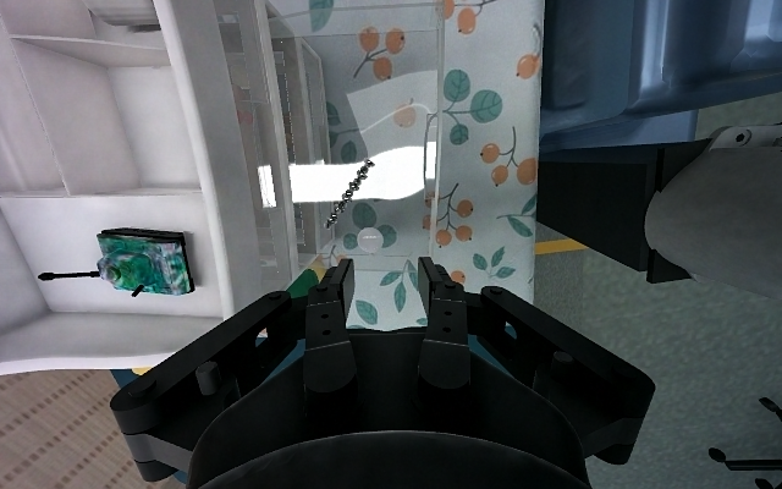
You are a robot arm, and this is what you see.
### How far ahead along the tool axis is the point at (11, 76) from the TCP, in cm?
0.7

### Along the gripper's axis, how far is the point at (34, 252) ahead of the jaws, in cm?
1.7

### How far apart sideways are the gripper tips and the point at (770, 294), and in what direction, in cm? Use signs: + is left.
-37.8

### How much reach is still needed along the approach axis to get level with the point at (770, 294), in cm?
7.6

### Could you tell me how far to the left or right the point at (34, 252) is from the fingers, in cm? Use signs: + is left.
22.2

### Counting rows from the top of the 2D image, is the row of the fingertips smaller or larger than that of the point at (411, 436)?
smaller

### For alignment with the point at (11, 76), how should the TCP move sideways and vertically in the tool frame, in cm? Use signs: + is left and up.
[18.3, 10.5]

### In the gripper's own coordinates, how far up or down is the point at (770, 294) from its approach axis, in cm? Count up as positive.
-5.8

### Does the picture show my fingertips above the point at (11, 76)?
no

